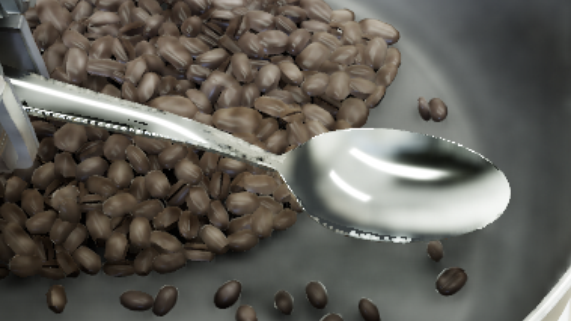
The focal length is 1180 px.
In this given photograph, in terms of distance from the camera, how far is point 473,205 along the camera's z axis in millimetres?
340

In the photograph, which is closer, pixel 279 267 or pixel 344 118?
pixel 279 267

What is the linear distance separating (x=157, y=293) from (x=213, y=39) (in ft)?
0.309

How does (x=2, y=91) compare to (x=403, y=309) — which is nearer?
(x=2, y=91)

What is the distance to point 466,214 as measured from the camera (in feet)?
1.110

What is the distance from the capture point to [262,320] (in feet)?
1.171

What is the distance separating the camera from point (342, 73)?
39.8 cm

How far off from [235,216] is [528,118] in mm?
99

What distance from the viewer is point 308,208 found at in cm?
33.9

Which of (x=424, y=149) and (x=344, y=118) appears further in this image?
(x=344, y=118)

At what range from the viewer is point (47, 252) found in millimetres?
366

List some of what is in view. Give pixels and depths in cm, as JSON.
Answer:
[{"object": "spoon", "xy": [326, 169], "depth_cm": 34.9}]

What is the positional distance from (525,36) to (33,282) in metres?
0.172

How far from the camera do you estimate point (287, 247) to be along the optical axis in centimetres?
37.0

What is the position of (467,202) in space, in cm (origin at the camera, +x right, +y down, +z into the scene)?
(5.3, 1.2, 34.1)

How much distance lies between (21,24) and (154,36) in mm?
89

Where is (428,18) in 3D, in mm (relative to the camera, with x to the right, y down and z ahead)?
(50, -49, 408)

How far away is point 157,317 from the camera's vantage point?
35.7cm
